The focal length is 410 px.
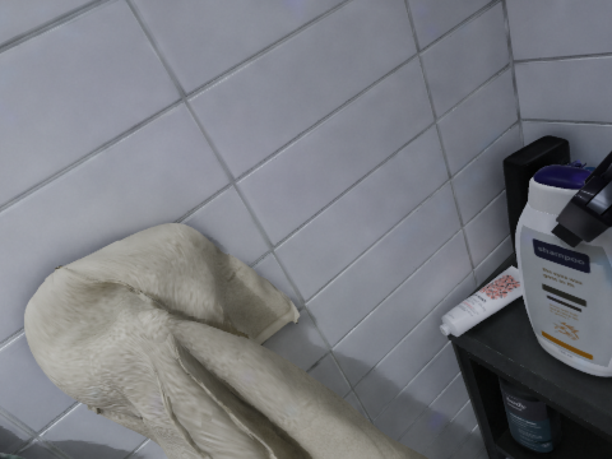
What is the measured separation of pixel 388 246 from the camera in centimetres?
44.9

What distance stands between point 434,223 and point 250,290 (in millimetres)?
245

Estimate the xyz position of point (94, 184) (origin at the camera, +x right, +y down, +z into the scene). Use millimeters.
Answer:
(-145, -31, 273)

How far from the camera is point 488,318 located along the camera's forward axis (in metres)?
0.519

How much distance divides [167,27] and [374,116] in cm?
20.0

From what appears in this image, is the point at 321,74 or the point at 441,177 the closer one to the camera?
the point at 321,74

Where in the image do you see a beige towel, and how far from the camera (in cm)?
(194, 383), 23.3 cm

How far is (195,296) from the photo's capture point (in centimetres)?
27.8

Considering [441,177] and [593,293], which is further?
[441,177]

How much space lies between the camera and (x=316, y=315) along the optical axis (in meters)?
0.418

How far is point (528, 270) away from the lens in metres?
0.411

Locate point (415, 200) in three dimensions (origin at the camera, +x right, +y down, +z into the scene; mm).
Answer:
(120, -32, 453)

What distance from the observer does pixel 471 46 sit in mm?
436

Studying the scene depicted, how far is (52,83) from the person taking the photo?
24.6 cm

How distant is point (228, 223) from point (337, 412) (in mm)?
169

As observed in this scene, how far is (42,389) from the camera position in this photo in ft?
0.950

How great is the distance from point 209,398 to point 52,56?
22.7 centimetres

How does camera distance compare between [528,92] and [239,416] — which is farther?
[528,92]
